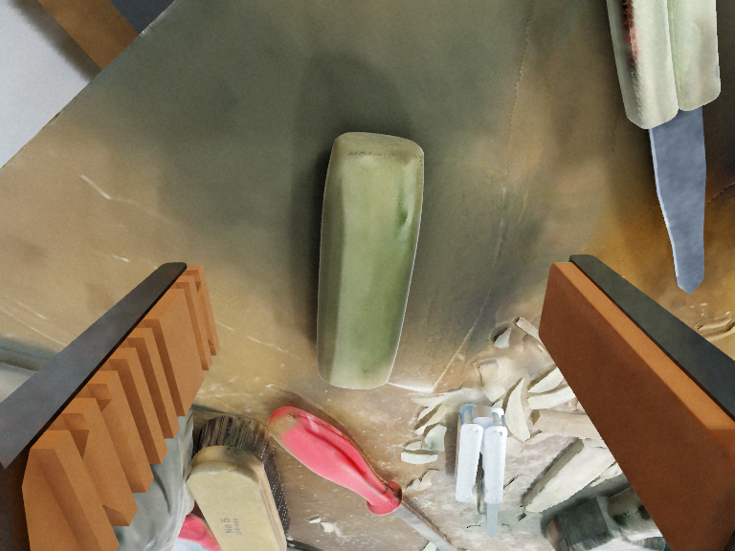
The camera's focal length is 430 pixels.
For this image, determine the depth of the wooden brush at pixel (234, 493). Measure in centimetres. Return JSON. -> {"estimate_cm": 24.7}
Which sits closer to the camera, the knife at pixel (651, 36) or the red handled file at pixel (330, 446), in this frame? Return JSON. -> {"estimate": "knife"}
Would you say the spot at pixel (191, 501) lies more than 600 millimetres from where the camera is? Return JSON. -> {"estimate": false}
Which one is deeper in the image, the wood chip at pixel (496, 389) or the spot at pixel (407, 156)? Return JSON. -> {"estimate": "wood chip at pixel (496, 389)"}
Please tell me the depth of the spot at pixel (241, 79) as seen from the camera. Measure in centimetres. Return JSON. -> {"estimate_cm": 14.4}
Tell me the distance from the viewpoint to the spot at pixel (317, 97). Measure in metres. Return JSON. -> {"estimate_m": 0.147}
